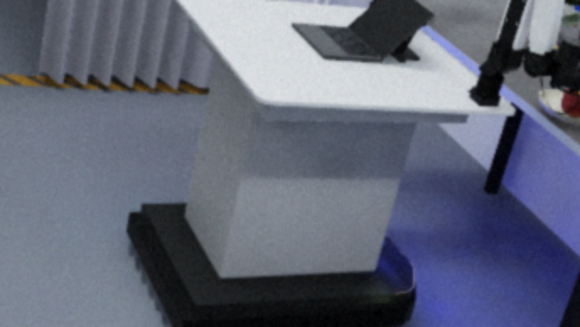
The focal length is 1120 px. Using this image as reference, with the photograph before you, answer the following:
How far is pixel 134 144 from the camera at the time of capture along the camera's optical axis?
3.891 metres

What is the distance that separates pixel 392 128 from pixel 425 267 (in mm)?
773

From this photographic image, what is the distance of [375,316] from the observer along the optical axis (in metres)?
3.074

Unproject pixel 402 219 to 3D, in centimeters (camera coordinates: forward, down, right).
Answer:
(382.3, 19.1, 38.0)

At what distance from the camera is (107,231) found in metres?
3.329

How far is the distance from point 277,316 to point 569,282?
1.202 m

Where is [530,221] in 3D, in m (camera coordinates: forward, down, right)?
(4.033, 0.207, 0.858)

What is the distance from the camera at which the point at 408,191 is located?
4.038m

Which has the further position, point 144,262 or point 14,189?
point 14,189

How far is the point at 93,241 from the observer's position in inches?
128.42

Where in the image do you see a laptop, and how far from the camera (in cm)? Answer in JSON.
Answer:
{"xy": [397, 26], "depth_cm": 294.8}

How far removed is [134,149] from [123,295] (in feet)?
2.975

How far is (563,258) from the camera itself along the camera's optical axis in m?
3.829

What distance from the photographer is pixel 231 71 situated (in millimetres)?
2778

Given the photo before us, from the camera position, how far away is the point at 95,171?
3652 millimetres

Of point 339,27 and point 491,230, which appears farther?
point 491,230

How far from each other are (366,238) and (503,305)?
0.618m

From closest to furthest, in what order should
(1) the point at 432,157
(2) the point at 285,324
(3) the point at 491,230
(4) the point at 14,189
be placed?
(2) the point at 285,324, (4) the point at 14,189, (3) the point at 491,230, (1) the point at 432,157
